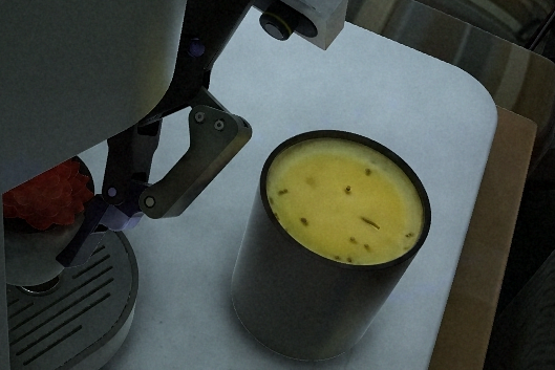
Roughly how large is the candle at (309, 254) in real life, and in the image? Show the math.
True size ≈ 12.7 cm
Edges: (254, 338), (382, 144)
Size in the image = √((382 - 254)² + (338 - 144)²) = 232 px
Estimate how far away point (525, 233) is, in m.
1.469
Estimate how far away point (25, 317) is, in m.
0.431
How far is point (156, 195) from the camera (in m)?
0.379
